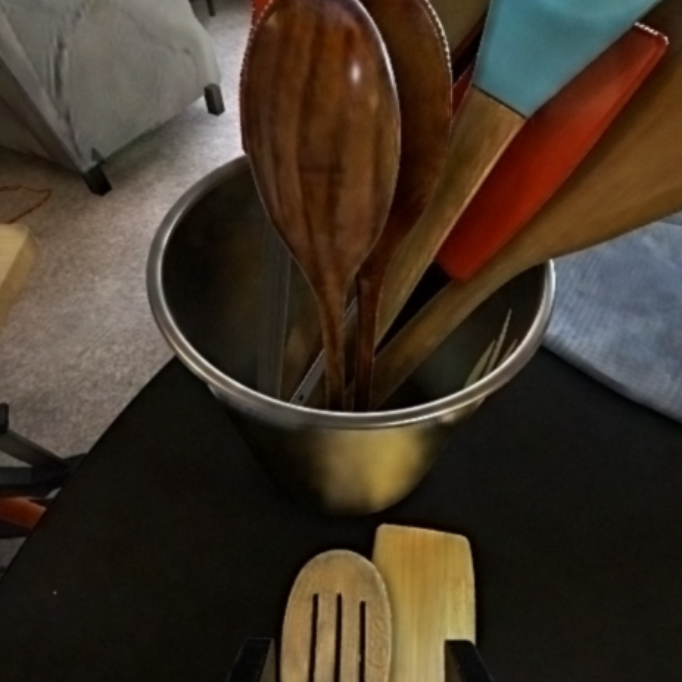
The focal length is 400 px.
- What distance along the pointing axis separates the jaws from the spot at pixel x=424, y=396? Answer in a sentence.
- Ignoring sideways offset, the spot at pixel x=424, y=396 is ahead of the fingertips along the approach axis by 18.8 cm.
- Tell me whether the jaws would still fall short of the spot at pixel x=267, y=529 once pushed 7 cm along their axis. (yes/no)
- Yes
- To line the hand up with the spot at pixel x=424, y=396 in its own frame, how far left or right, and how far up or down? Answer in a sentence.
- To center the spot at pixel x=424, y=396 on the tool axis, the gripper moves 5.2 cm to the right and 7.7 cm up.
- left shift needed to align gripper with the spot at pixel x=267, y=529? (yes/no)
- Yes
